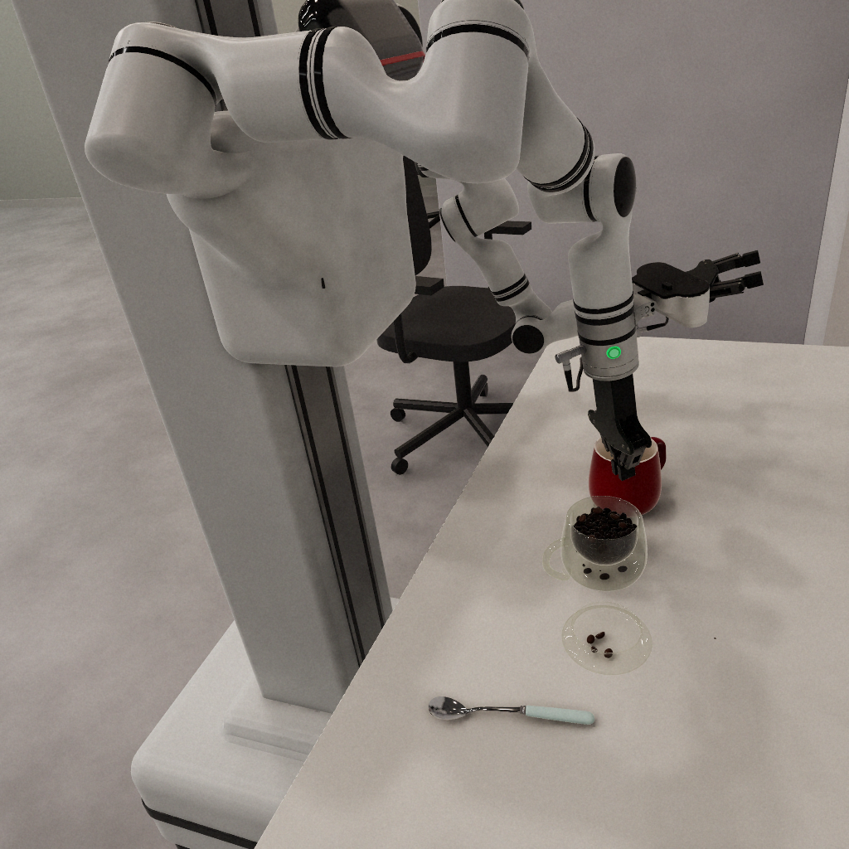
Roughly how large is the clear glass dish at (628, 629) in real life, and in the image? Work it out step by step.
Actual size: about 8.2 cm
Edges: (577, 611), (635, 668)
Size in pixels = sqrt((635 - 577)^2 + (668 - 611)^2) = 81 px
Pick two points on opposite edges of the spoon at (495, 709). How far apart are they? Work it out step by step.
Actual size: about 15.5 cm
Edges: (427, 707), (591, 713)
Size in pixels = sqrt((591 - 427)^2 + (713 - 707)^2) = 164 px
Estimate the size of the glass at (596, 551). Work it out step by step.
Actual size: about 11.1 cm
Edges: (586, 587), (612, 496)
Size in pixels = sqrt((612 - 586)^2 + (587 - 496)^2) = 95 px
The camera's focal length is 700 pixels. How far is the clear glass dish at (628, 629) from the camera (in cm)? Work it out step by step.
Distance from the camera = focal length * actual size / size in pixels = 700 * 8.2 / 81 = 70.9 cm
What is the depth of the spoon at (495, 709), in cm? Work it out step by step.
Distance from the camera = focal length * actual size / size in pixels = 700 * 15.5 / 164 = 66.2 cm
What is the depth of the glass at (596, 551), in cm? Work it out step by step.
Distance from the camera = focal length * actual size / size in pixels = 700 * 11.1 / 95 = 81.8 cm
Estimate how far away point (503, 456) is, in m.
1.06
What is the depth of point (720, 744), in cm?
62.1
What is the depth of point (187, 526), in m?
2.26
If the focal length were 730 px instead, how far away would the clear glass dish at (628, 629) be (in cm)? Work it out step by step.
Distance from the camera = focal length * actual size / size in pixels = 730 * 8.2 / 81 = 73.9 cm
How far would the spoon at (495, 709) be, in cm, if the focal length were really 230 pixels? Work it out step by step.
Distance from the camera = focal length * actual size / size in pixels = 230 * 15.5 / 164 = 21.7 cm
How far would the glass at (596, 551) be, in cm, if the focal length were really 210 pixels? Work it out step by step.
Distance from the camera = focal length * actual size / size in pixels = 210 * 11.1 / 95 = 24.5 cm
